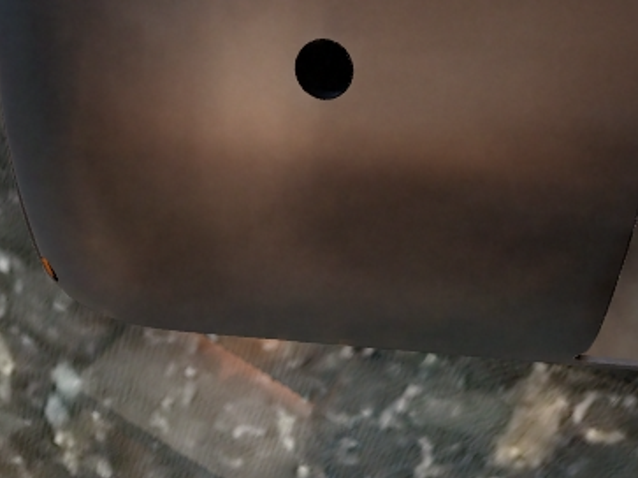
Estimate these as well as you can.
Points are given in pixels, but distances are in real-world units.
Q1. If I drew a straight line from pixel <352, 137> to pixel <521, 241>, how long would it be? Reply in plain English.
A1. ~2.9 centimeters

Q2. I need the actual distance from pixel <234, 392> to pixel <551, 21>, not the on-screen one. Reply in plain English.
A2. That's roughly 11.5 centimeters.

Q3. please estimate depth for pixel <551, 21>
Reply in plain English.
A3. It's roughly 10.3 centimeters from the lens.

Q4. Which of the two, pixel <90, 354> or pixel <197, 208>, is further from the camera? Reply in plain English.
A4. Pixel <90, 354> is deeper.

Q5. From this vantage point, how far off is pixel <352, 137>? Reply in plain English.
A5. Approximately 11.6 centimeters.

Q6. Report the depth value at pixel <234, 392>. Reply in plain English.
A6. 18.7 centimeters from the camera.

